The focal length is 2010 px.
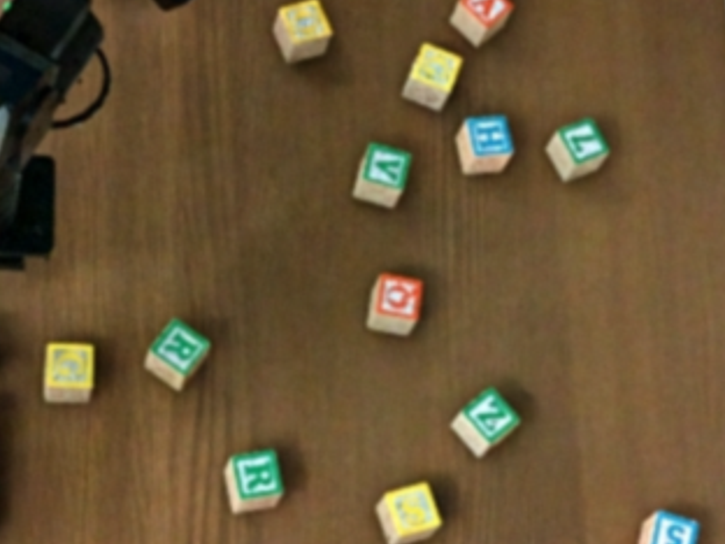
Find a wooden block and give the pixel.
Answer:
(677, 540)

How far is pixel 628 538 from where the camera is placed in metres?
1.367

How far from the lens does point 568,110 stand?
1487 mm

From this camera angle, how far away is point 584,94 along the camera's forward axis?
4.906 ft

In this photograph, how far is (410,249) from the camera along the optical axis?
141.7 centimetres

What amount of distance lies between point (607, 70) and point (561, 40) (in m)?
0.041

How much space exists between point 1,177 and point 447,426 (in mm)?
397

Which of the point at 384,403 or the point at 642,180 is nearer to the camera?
the point at 384,403

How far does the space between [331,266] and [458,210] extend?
4.15 inches

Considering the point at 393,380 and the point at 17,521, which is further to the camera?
the point at 393,380

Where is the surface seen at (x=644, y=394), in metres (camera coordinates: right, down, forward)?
(0.197, 0.085, 1.411)

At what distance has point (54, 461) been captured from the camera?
1307mm

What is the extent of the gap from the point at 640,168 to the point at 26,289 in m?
0.457

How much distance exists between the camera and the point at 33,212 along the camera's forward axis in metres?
1.202

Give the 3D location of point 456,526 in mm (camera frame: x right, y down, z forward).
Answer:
(63, 170, 1345)

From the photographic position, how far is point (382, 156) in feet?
4.620

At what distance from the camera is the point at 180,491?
1.316 m
